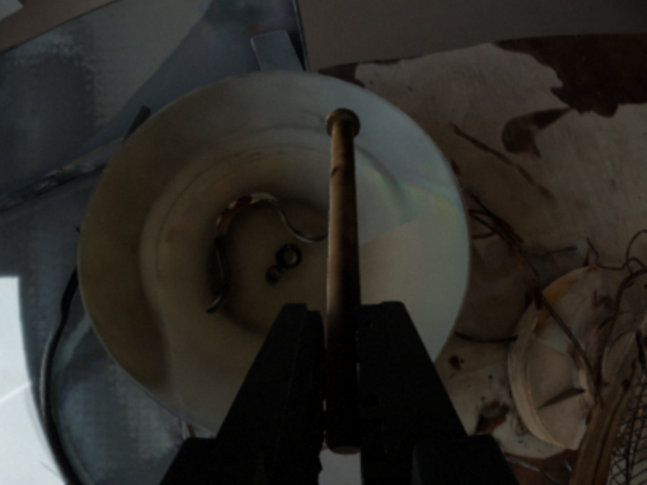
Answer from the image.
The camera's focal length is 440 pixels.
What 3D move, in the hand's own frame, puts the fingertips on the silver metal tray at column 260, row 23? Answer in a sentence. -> Head 2.2 in left, 4.2 in up and 8.6 in forward.
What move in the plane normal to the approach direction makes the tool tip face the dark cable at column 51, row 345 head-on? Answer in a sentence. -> 6.9 in left and 3.0 in down should do it.
